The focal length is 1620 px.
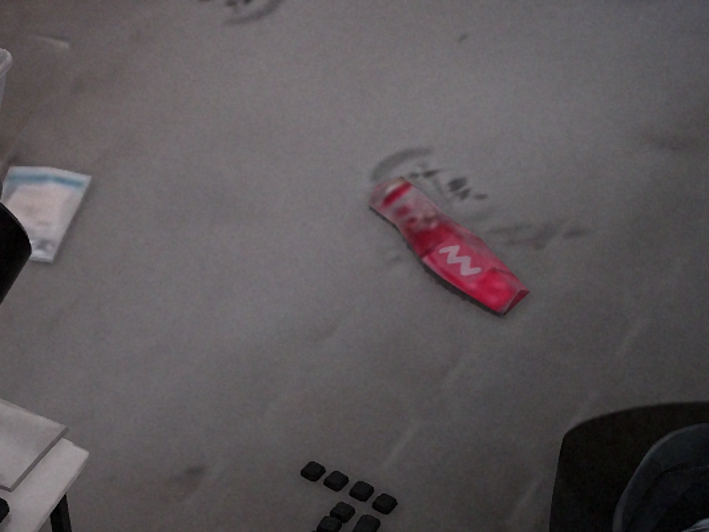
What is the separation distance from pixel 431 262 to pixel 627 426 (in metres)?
0.349

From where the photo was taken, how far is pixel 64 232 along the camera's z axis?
172.0 centimetres

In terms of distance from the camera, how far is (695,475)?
4.332 ft

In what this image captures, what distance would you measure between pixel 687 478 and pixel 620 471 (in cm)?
5.9

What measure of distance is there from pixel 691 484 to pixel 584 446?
0.105m

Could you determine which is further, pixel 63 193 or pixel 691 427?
pixel 63 193

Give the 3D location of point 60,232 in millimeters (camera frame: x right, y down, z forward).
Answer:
(-311, -36, 1720)

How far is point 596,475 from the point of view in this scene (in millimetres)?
1357

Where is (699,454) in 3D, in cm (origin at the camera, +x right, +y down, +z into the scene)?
(28.9, 15.8, 135.5)

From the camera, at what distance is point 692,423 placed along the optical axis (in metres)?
1.397

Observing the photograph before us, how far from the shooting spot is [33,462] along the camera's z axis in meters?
1.258

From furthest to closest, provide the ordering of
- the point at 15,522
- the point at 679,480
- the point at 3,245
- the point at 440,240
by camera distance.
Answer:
the point at 440,240, the point at 679,480, the point at 15,522, the point at 3,245

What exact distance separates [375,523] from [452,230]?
41.1 centimetres

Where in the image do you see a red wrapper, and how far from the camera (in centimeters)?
(438, 242), 169.7 centimeters

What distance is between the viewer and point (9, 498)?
124.3cm

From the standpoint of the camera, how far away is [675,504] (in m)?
1.363

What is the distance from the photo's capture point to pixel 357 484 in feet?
4.722

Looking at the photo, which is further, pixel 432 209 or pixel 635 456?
pixel 432 209
